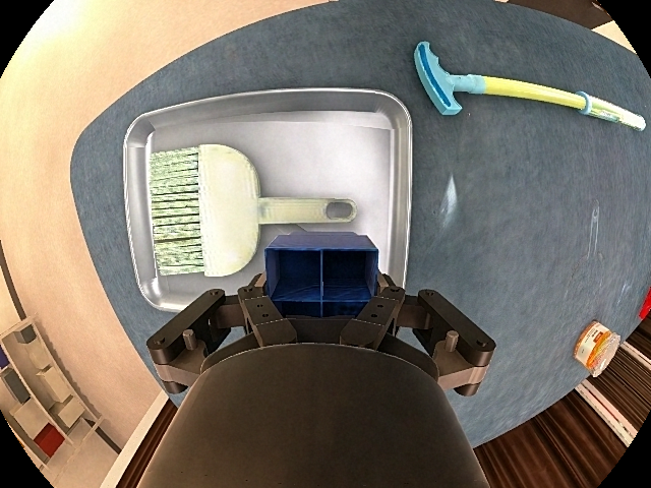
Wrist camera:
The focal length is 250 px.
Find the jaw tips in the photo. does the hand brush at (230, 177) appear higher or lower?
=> Higher
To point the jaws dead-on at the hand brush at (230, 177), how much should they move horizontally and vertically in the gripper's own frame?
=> Left 3.1 in; up 2.9 in
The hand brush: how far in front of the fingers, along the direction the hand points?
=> 1.6 in
